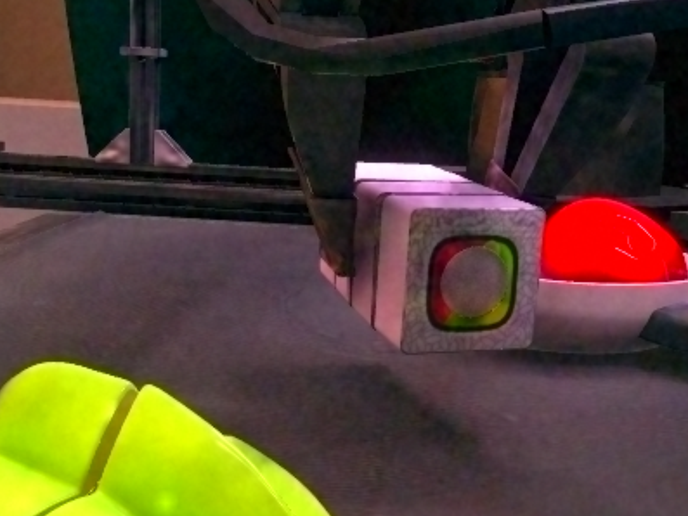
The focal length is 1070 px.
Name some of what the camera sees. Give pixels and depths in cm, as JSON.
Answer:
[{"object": "red fruit", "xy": [661, 241], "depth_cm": 37.4}, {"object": "pan", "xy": [581, 317], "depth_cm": 36.2}, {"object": "white block", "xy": [468, 283], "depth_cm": 26.8}]

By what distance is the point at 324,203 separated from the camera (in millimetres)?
283

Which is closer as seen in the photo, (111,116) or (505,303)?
(505,303)

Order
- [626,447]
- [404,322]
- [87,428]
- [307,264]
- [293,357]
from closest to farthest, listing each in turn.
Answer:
1. [87,428]
2. [404,322]
3. [626,447]
4. [293,357]
5. [307,264]

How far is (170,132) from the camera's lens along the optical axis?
35.30 inches

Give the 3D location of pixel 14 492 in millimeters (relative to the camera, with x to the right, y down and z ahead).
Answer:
(-48, 34, 158)

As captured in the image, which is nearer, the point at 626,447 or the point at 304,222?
the point at 626,447

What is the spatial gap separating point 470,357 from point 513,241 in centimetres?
11.3

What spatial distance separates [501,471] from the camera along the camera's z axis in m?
0.264

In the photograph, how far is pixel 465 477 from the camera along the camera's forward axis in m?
0.259

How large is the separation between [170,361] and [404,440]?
3.95 inches

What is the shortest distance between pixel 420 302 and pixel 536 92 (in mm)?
79

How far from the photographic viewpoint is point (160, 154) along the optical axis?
866 millimetres

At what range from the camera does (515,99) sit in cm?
30.5

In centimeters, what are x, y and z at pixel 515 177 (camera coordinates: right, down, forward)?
(4.8, -2.2, 30.0)

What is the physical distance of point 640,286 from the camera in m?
0.362

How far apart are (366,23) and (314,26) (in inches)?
25.03

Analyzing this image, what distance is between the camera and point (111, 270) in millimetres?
502
